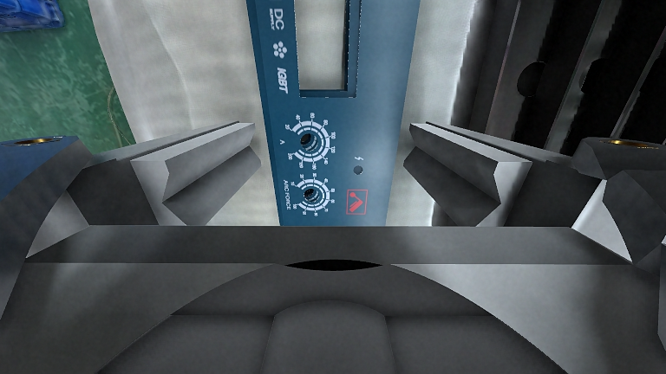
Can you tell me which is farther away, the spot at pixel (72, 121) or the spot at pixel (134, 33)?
The spot at pixel (72, 121) is deeper.
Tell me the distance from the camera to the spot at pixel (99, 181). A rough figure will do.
Maybe 4 cm.
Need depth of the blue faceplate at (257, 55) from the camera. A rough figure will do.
Maybe 9 cm.
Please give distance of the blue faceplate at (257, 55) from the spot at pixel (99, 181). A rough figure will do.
I'd say 7 cm.
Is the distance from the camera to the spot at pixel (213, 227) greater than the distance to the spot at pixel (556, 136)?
nope
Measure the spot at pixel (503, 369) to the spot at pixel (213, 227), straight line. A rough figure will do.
That's roughly 3 cm.
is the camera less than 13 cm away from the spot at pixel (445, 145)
yep
